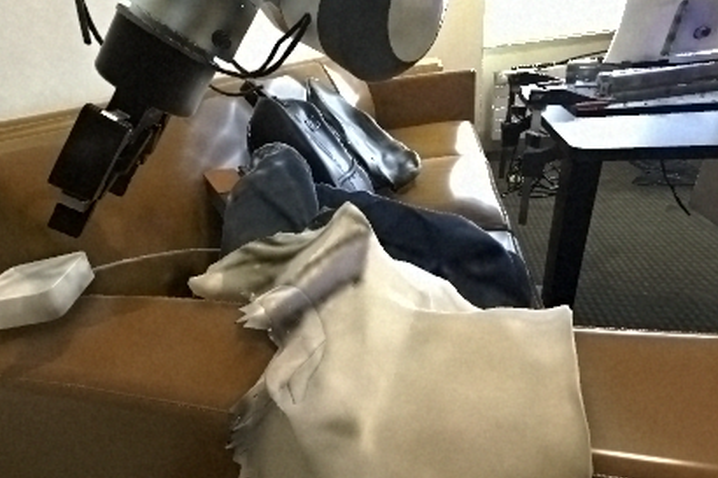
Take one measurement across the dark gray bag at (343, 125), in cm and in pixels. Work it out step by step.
True span ≈ 39.8 cm
Endpoints: (306, 96), (411, 180)
Apparent span = √((411 − 306)² + (180 − 96)²) = 134 px
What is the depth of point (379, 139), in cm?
123.1
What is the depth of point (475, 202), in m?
0.949
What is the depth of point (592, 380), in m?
0.198
